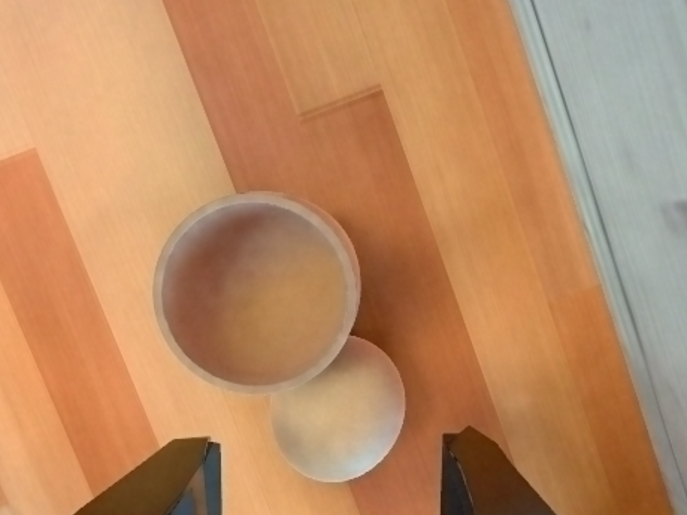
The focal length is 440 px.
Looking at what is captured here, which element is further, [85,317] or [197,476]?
[85,317]

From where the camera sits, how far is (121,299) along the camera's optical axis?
0.161 m

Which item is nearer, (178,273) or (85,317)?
(178,273)

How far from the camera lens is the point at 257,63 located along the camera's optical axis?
150mm

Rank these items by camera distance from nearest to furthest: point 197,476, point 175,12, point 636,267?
point 197,476, point 636,267, point 175,12

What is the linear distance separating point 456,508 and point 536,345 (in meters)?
0.086

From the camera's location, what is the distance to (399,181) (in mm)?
152

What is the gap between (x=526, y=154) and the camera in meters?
0.149

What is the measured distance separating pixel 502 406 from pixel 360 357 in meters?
0.066

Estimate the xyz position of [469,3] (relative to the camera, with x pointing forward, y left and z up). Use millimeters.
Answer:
(145, -43, 85)

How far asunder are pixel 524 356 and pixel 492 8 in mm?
120

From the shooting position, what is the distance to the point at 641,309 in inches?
5.25

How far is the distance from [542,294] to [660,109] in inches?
2.94

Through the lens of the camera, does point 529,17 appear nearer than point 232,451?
Yes

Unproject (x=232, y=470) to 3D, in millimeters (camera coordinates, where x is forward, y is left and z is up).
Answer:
(166, 40, -78)

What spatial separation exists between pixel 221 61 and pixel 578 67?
0.368 ft

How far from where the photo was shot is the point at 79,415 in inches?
6.55

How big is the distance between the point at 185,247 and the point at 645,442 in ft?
0.559

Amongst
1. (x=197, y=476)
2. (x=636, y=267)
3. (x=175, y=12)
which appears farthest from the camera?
(x=175, y=12)

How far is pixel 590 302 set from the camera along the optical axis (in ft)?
0.505

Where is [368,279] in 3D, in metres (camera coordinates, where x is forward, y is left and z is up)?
(0.156, -0.009, -0.008)

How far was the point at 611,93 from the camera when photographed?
0.110 metres

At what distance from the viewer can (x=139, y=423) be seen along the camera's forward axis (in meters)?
0.166
